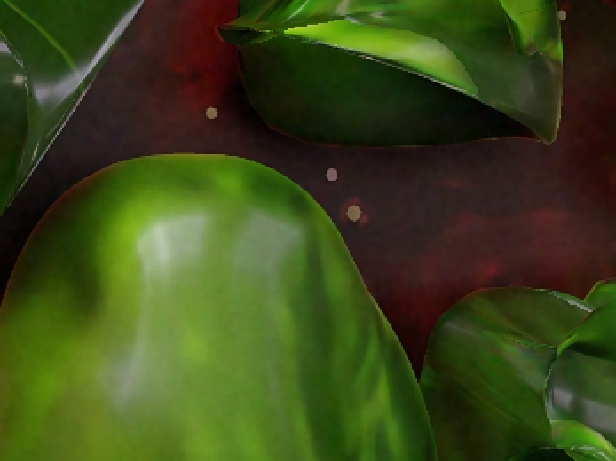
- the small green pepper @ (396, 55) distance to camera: 0.177 metres.
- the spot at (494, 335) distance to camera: 0.211 metres.
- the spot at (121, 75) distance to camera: 0.204 metres.
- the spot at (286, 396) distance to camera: 0.152 metres.
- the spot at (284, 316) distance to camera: 0.156 metres.
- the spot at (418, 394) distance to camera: 0.186 metres.
